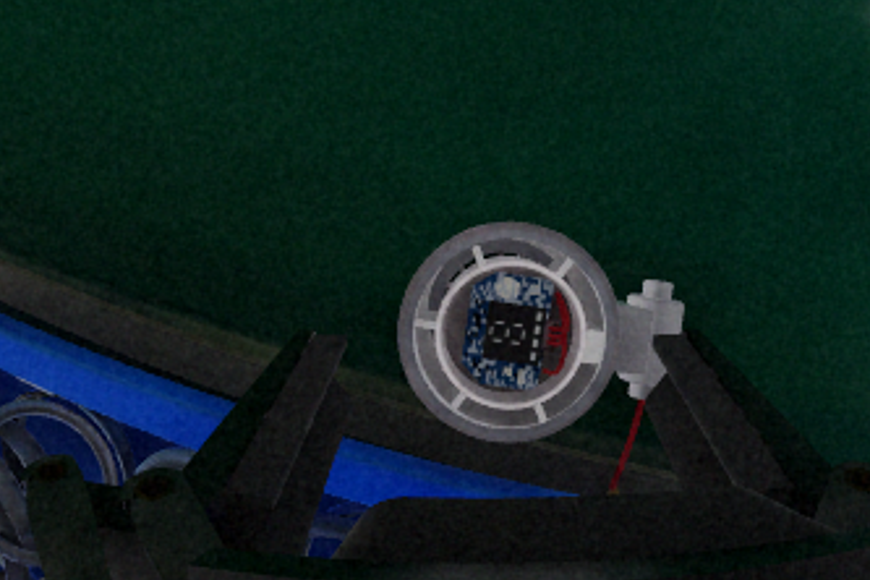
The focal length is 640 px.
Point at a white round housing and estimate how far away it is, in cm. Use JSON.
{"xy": [534, 325], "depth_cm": 17.0}
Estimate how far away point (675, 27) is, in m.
0.214
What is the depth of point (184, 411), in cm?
16.7
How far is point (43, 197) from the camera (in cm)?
21.7
